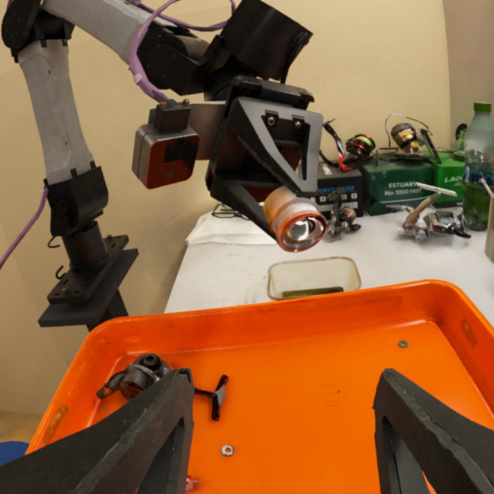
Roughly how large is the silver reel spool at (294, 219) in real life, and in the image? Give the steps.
Actual span ≈ 4.2 cm
Edges: (279, 187), (309, 248)
Span in pixels = √((309 − 279)² + (248 − 187)²) = 68 px
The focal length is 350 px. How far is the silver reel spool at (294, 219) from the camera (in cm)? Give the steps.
Depth = focal length × actual span / span in pixels = 350 × 4.2 / 68 = 21.6 cm
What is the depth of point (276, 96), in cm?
23.6
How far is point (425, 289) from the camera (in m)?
0.35
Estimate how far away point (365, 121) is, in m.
0.74
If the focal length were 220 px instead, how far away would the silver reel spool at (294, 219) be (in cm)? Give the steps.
Depth = focal length × actual span / span in pixels = 220 × 4.2 / 68 = 13.6 cm
